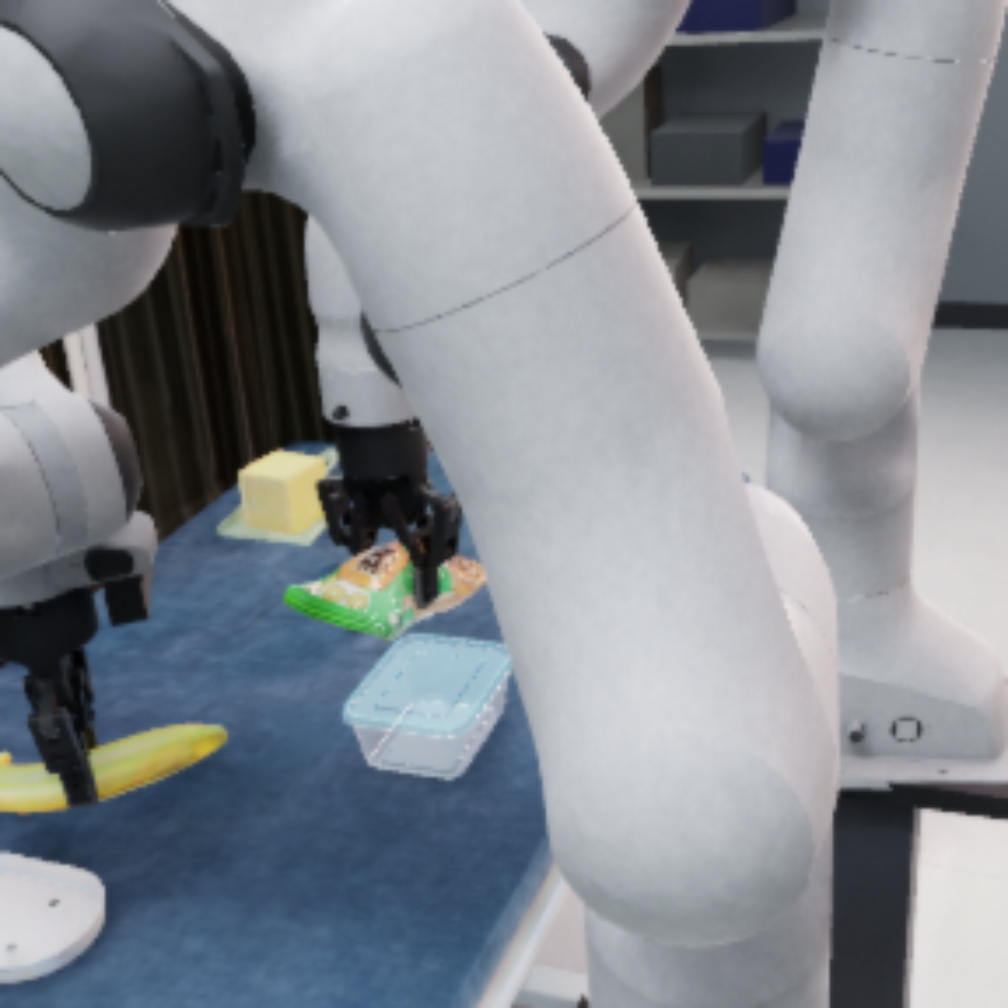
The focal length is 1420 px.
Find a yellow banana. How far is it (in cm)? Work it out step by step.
Position in the image: (113, 778)
Edge pixels: (94, 775), (227, 731)
Apparent size = sqrt((227 - 94)**2 + (775 - 731)**2) = 140 px
Actual size ~ 10.5 cm
Depth = focal length * actual size / apparent size = 1420 * 10.5 / 140 = 106.5 cm
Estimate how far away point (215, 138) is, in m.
0.489
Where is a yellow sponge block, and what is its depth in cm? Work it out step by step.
Position in the image: (288, 488)
Edge pixels: (281, 452), (281, 531)
Apparent size = 531 - 452 = 79 px
Actual size ~ 9.3 cm
Depth = focal length * actual size / apparent size = 1420 * 9.3 / 79 = 167.2 cm
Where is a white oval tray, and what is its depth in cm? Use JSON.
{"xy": [5, 943], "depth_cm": 99.5}
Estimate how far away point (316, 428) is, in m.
1.911
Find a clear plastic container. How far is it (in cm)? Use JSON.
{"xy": [421, 757], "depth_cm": 112.8}
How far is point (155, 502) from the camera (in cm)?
171.1
